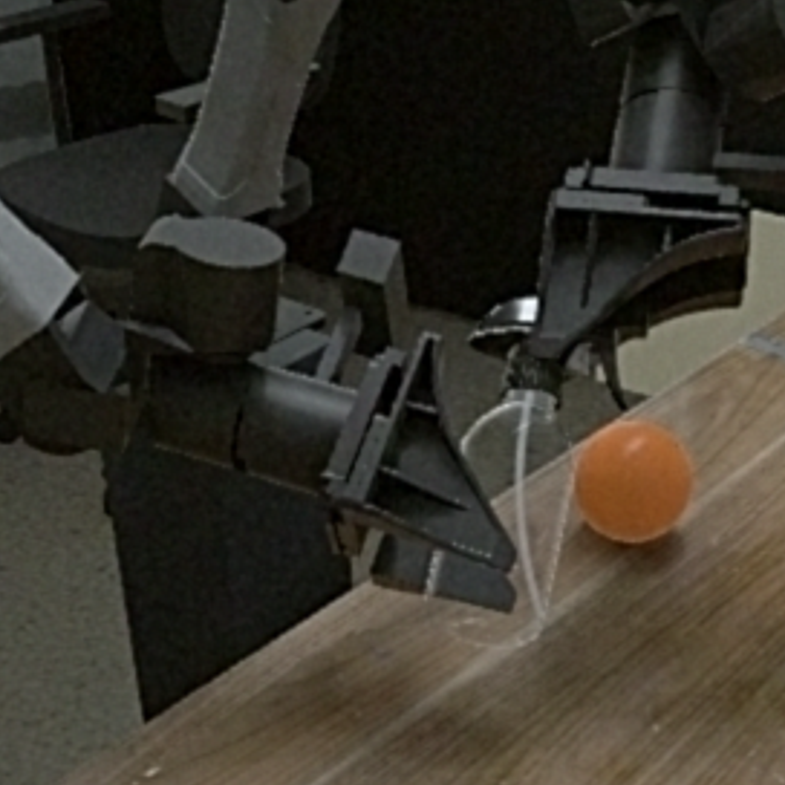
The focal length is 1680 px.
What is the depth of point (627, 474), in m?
1.01
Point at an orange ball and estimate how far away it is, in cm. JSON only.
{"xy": [624, 486], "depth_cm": 101.3}
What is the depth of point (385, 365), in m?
0.84
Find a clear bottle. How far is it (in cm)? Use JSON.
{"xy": [474, 595], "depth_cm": 80.1}
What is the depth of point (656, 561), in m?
1.04
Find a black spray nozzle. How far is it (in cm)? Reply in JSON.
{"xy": [549, 376], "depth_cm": 85.7}
